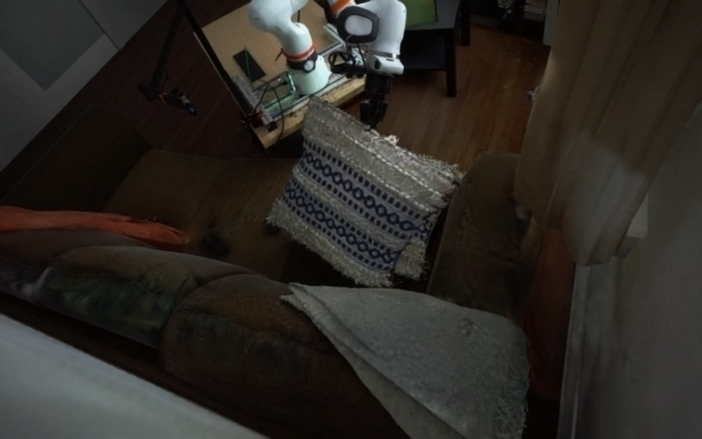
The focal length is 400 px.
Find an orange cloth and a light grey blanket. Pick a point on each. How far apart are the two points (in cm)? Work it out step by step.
Orange cloth: at (23, 216), depth ≈ 149.2 cm
Light grey blanket: at (474, 368), depth ≈ 81.0 cm
Offset across the image ≈ 149.8 cm
Depth offset = 149.2 - 81.0 = 68.2 cm
Straight-line distance = √(offset across the image² + depth offset²) = √(149.8² + 68.2²) = 164.6 cm
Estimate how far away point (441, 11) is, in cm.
217.1
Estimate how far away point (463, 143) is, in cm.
223.1
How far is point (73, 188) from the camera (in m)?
1.826
